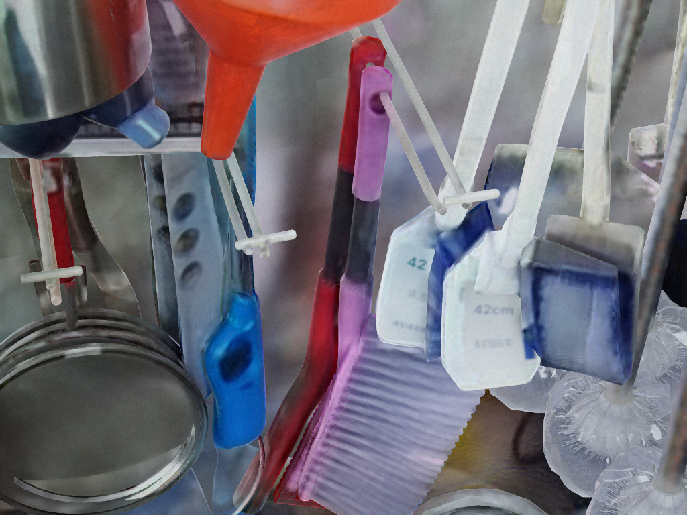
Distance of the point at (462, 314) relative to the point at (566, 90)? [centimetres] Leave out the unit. 17.2
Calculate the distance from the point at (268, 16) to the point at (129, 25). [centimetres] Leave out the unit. 5.2
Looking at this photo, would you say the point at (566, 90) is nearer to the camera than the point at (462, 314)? Yep.
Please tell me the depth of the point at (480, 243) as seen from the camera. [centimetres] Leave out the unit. 79.9
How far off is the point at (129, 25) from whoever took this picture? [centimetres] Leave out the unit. 46.0
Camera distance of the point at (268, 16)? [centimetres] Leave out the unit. 44.0
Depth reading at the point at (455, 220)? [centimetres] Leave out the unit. 80.0
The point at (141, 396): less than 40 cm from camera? Nope.
